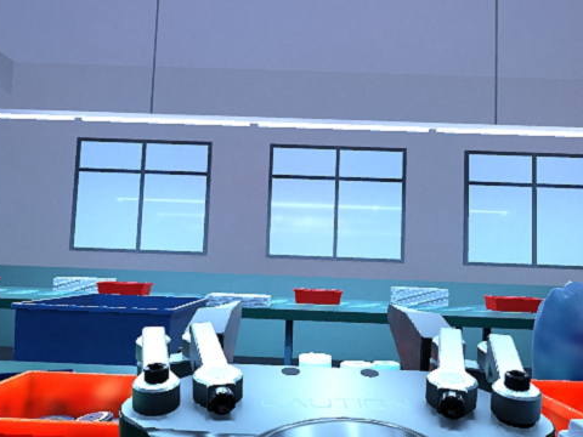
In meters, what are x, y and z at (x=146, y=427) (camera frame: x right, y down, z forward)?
(-0.029, 0.041, 0.108)

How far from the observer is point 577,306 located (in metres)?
1.054

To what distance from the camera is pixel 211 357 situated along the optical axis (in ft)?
0.425

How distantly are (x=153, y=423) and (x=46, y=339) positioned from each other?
1.449m

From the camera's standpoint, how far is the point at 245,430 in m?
0.109

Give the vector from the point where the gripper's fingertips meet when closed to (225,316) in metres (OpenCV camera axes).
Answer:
(-0.033, -0.005, -0.046)

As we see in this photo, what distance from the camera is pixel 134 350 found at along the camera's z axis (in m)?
1.396

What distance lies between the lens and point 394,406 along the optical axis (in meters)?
0.121

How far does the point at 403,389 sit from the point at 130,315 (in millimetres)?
1360

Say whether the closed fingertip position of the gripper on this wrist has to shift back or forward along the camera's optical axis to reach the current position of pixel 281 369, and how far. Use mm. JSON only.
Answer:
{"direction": "back", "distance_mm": 95}

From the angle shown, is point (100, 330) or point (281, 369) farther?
point (100, 330)

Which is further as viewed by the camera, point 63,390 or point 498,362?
point 63,390

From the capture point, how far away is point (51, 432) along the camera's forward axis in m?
0.483

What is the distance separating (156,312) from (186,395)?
4.346 ft

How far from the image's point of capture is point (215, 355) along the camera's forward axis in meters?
0.131

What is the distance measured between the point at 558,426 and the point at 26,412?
653 millimetres

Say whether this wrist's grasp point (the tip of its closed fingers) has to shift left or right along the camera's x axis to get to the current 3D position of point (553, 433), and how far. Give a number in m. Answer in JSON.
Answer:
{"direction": "right", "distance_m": 0.044}

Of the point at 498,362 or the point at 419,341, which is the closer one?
the point at 498,362

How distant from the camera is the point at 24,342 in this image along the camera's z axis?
140.2 cm

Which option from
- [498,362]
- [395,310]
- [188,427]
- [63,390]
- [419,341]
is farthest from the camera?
[63,390]

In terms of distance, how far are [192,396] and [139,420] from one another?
0.57 inches

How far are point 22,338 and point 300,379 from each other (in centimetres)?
147.1

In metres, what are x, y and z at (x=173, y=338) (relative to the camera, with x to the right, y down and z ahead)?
(-0.314, 0.317, 1.448)

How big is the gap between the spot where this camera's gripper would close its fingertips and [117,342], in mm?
1281

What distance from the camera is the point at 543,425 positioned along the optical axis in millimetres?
115

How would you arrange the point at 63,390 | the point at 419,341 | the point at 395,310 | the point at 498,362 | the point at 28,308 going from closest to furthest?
the point at 498,362
the point at 419,341
the point at 395,310
the point at 63,390
the point at 28,308

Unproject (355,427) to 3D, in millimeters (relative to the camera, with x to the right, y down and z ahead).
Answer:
(10, 33, 87)
